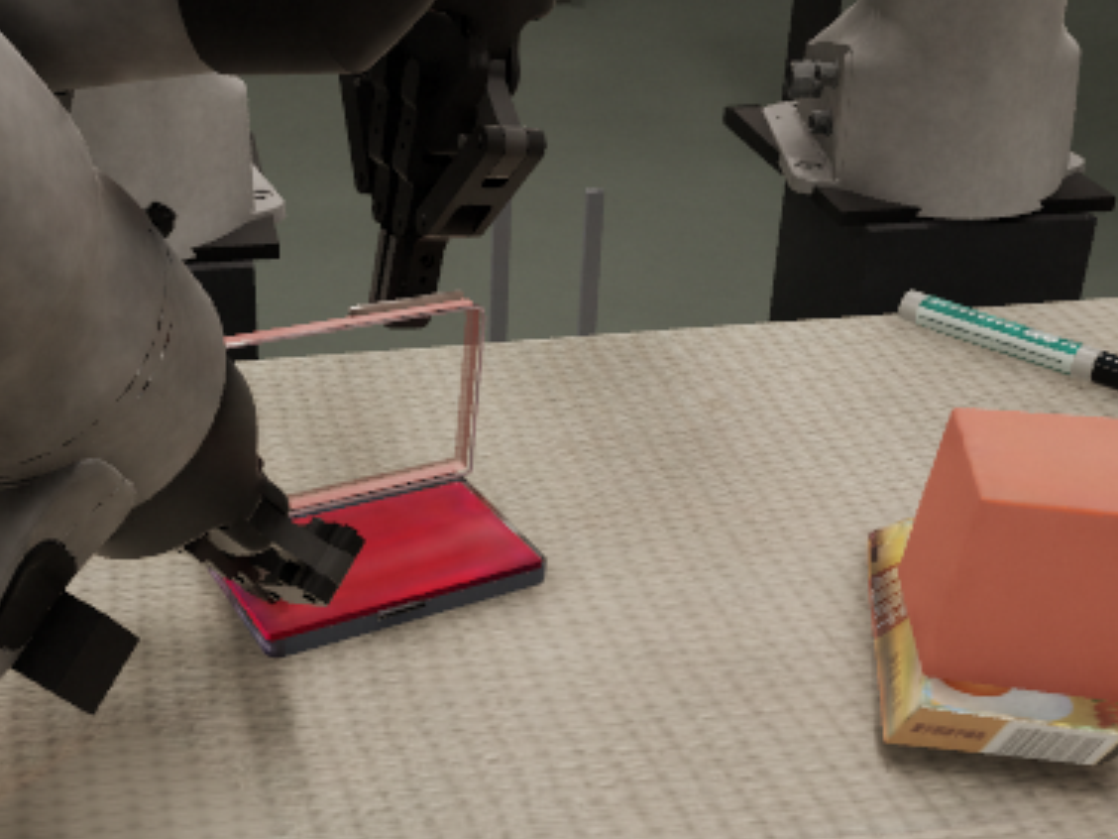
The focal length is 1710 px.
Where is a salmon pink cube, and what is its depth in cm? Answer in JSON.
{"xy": [1045, 522], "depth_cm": 53.4}
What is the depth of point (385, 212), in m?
0.663
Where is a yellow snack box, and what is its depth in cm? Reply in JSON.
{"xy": [964, 709], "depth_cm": 55.3}
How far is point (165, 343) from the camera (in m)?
0.433
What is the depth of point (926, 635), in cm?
57.2
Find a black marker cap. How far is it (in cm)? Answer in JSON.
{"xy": [1110, 370], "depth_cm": 80.0}
